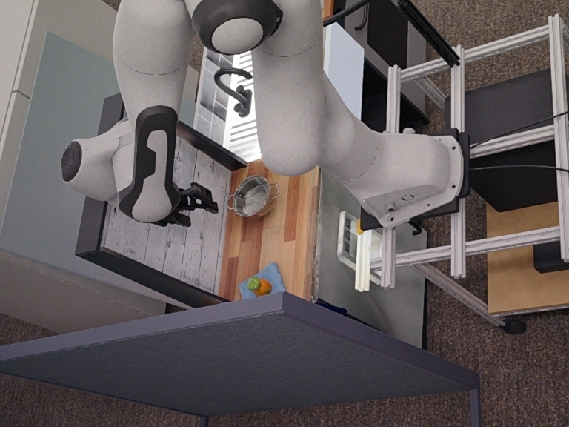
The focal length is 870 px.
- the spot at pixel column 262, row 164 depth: 1.95 m
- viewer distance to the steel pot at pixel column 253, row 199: 1.92 m
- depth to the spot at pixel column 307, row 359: 1.76 m
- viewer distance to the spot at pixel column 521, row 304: 1.84 m
